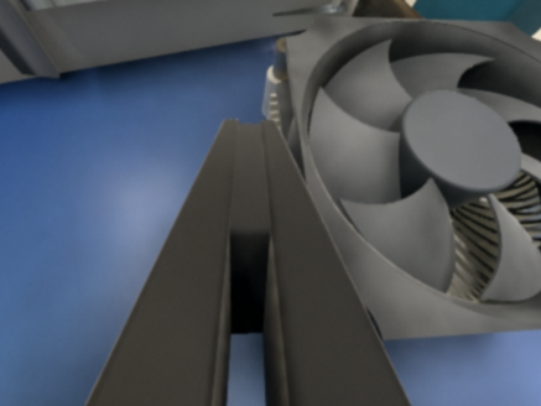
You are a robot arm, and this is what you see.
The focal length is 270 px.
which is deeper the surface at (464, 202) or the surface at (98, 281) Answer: Between the surface at (464, 202) and the surface at (98, 281), the one lying at greater depth is the surface at (98, 281).
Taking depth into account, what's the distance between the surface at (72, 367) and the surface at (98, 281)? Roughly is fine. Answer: Measured point to point, the surface at (72, 367) and the surface at (98, 281) are 2 cm apart.
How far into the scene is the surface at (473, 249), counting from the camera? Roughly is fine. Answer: From the viewpoint of this photo, the surface at (473, 249) is 8 cm away.
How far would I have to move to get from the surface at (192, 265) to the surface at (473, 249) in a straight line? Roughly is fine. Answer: The direct distance between the surface at (192, 265) and the surface at (473, 249) works out to 8 cm.
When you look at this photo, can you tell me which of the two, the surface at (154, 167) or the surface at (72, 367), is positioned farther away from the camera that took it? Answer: Comparing the surface at (154, 167) with the surface at (72, 367), the object at greater depth is the surface at (154, 167).
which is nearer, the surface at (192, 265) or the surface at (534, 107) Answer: Measured from the camera, the closer of the surface at (192, 265) and the surface at (534, 107) is the surface at (192, 265).
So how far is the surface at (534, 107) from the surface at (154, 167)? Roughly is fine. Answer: Measured in 3D, the distance from the surface at (534, 107) to the surface at (154, 167) is 13 cm.
